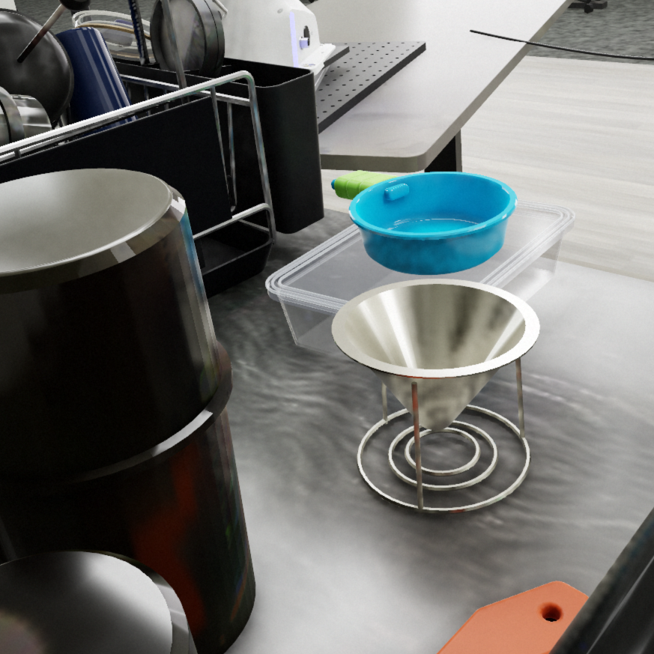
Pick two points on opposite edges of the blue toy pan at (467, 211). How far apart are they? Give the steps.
Physical size ≈ 10.6 cm
Edges: (352, 221), (507, 224)
Size in the image = sqrt((507 - 352)^2 + (224 - 221)^2) = 155 px
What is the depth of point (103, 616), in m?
0.25
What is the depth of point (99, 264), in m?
0.29
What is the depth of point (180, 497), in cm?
34.6
